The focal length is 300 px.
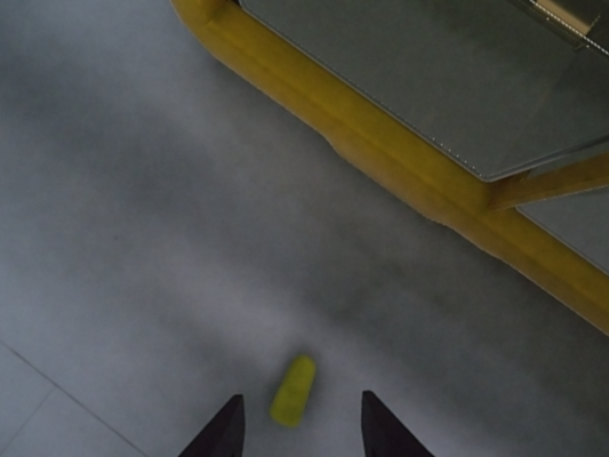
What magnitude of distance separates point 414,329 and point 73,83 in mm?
184

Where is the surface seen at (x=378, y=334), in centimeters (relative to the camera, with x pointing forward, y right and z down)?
(12.7, 3.2, 4.5)

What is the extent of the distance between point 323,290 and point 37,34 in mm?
171

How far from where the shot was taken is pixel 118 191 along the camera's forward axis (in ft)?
0.43

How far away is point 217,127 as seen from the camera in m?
0.13

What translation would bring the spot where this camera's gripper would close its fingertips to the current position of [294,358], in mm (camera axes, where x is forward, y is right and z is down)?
(30, -4, -3)

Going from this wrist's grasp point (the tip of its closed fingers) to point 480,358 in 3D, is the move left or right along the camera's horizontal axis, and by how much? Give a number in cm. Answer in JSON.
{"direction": "right", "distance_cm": 7.6}

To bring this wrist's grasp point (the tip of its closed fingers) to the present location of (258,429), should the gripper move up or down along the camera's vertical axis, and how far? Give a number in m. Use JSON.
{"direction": "down", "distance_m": 0.025}

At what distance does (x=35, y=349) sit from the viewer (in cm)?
12.7

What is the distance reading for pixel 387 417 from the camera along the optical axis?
7.6 cm

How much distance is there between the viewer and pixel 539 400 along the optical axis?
4.88 inches

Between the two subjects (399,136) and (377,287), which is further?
(377,287)

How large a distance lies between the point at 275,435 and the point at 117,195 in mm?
121

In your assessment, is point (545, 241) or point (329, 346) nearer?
point (545, 241)

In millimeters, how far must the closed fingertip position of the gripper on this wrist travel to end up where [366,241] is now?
68

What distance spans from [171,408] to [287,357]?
5.1cm

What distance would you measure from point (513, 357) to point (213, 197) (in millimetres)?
147

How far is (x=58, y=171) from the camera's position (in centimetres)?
13.3

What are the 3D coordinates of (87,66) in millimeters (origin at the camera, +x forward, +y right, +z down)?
(136, -96, -72)

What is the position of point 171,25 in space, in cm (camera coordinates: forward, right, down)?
(13.8, -6.0, -9.2)

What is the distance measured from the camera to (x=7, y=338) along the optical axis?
5.01 inches

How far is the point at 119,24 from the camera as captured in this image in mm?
138

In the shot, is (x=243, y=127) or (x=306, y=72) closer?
(x=306, y=72)

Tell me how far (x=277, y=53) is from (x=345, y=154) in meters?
0.05

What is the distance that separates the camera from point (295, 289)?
0.13m
